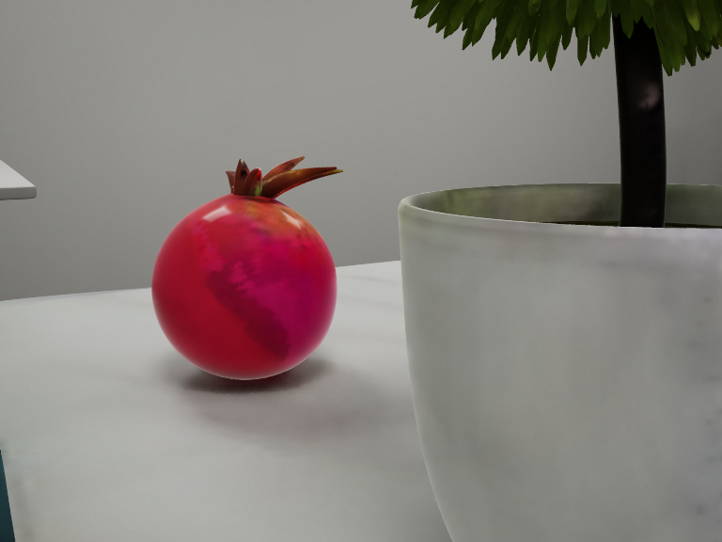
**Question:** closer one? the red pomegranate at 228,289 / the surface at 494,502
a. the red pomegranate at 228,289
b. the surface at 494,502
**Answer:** b.

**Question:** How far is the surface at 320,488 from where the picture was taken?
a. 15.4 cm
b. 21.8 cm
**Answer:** b.

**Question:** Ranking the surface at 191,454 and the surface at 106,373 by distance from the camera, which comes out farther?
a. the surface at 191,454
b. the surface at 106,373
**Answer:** b.

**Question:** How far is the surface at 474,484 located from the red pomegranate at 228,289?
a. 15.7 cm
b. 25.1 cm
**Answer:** a.

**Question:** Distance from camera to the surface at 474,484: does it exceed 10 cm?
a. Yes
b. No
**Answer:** a.

